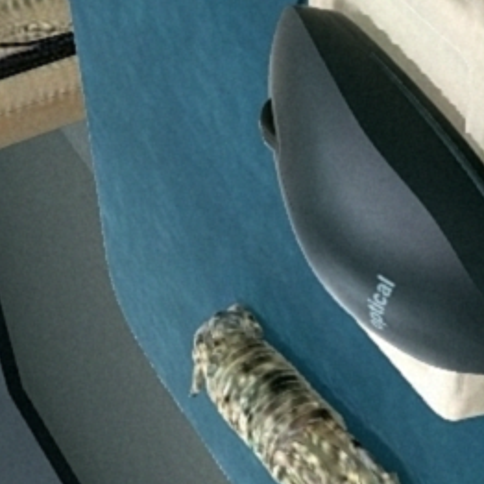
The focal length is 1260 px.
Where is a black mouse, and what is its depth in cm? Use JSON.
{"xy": [407, 237], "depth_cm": 29.3}
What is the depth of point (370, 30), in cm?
32.6
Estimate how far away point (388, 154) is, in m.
0.293
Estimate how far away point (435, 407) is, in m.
0.384
